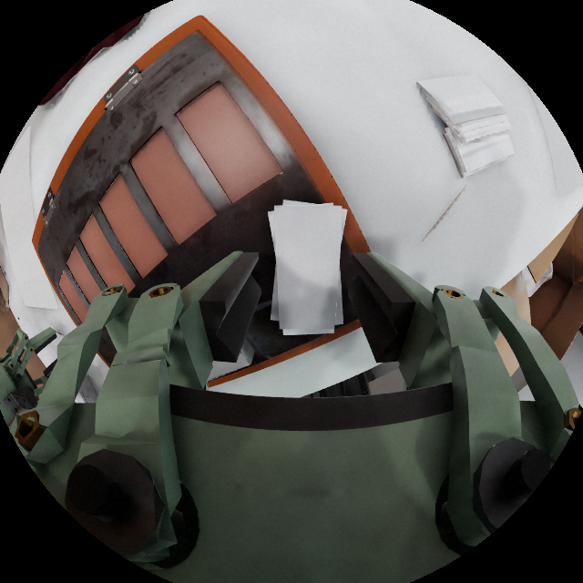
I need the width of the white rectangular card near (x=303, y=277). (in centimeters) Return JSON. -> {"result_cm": 3.5}
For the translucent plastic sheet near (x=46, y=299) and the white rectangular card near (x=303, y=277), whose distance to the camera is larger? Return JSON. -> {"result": "translucent plastic sheet"}
